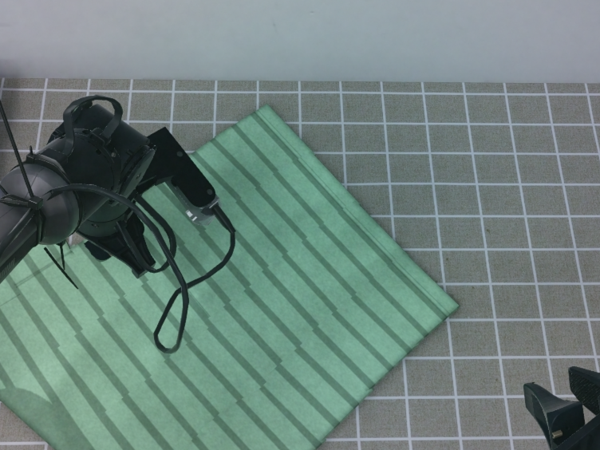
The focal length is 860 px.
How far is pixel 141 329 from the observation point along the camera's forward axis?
2.736 feet

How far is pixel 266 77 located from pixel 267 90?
0.056 ft

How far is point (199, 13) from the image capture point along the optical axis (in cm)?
88.9

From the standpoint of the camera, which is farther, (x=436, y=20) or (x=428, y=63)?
(x=428, y=63)

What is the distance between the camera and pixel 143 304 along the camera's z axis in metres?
0.846

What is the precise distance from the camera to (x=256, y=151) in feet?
3.065

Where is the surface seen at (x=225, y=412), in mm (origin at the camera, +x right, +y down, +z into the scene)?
(-69, 173, 798)

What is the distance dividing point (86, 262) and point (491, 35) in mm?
490

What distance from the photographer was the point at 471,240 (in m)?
0.901

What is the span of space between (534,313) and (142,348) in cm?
38.9

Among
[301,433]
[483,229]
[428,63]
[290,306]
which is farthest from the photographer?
[428,63]

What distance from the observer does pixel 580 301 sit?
0.873 metres

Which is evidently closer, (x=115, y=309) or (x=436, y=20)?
(x=115, y=309)

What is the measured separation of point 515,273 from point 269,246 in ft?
0.835

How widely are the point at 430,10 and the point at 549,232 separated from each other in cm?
26.3

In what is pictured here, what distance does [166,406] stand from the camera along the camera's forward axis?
79.9 cm

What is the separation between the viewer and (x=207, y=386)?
81.0 centimetres

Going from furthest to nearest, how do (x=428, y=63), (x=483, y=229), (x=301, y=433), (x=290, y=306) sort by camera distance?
(x=428, y=63) > (x=483, y=229) > (x=290, y=306) > (x=301, y=433)

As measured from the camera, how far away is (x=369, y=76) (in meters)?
0.987

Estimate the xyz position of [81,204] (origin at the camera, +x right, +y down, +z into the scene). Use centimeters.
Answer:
(-14.5, -1.4, 57.5)

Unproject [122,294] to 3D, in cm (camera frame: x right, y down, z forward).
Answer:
(-17.5, 6.8, 85.0)

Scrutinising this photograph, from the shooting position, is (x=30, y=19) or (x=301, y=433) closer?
(x=301, y=433)

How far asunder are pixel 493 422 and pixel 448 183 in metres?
0.261
